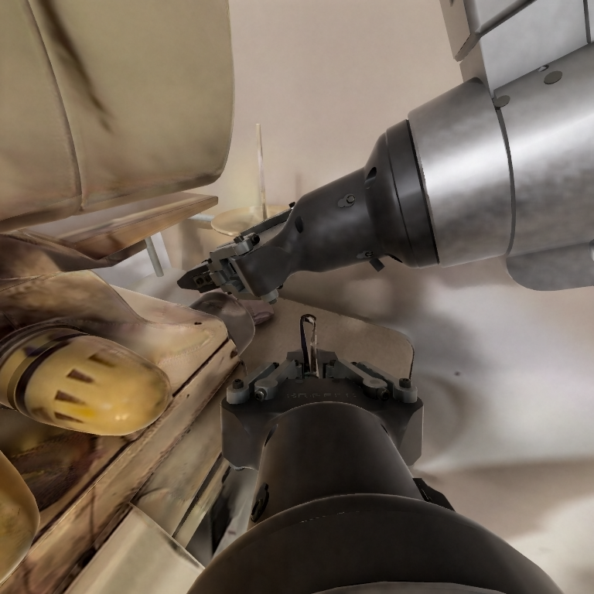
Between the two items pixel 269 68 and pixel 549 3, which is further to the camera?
pixel 269 68

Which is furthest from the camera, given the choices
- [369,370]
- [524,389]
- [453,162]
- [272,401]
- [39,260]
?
[524,389]

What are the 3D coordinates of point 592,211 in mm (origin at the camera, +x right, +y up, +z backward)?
(96, 28, -80)

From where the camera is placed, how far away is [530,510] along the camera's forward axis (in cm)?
42.8

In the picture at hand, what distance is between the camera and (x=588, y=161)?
0.072 m

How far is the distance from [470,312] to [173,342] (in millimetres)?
332

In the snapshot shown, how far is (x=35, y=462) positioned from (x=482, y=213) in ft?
0.542

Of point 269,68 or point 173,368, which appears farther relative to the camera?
point 269,68

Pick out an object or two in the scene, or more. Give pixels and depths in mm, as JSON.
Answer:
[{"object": "tension knob", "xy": [54, 391], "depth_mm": 50}]

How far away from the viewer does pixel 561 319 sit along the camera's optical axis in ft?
0.866

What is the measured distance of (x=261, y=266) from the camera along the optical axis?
0.129m

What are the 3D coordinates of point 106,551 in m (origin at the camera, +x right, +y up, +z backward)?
(-0.069, -0.091, -0.088)

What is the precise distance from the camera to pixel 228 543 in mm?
151

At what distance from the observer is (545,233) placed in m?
0.089

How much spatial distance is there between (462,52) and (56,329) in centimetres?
16.7

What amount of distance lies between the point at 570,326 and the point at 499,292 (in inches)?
2.99

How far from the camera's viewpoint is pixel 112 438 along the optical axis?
94 millimetres

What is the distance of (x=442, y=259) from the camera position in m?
0.108
